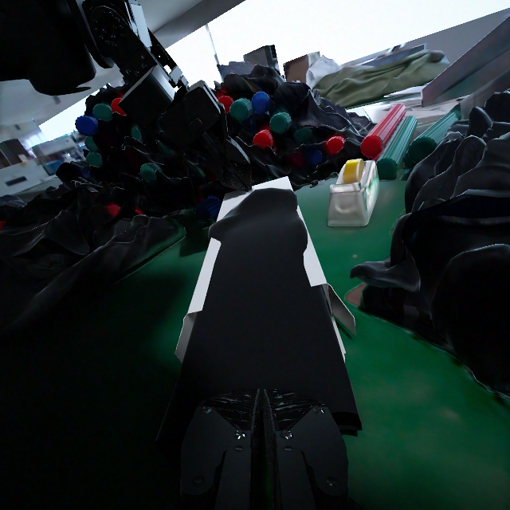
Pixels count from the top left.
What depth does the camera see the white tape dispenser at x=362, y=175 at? 356 mm
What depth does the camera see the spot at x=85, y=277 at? 382 mm
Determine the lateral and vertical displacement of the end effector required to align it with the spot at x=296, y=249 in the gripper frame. 36 mm to the right, 106 mm up
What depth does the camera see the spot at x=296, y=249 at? 258 mm
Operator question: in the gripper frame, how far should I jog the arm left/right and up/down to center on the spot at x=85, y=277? 262 mm to the left, 85 mm up
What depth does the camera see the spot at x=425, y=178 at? 245 mm
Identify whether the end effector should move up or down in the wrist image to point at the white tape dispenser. up
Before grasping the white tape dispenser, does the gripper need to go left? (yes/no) no
